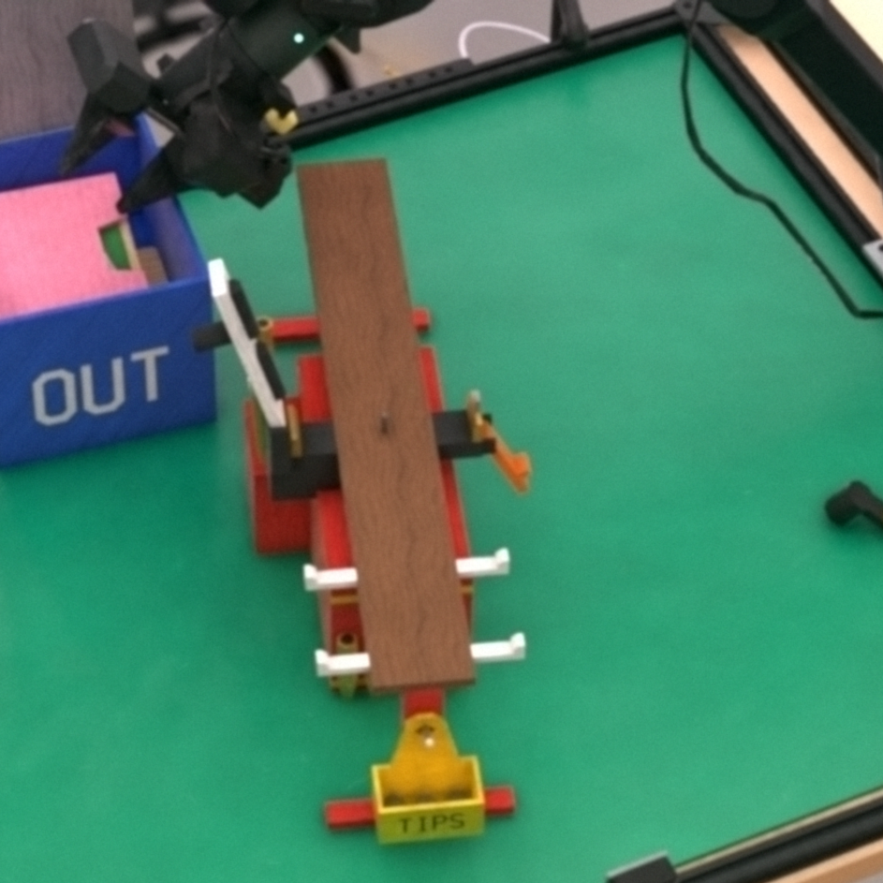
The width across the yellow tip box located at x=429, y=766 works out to 0.07 m.
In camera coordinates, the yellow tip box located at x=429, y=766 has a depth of 2.32 m.
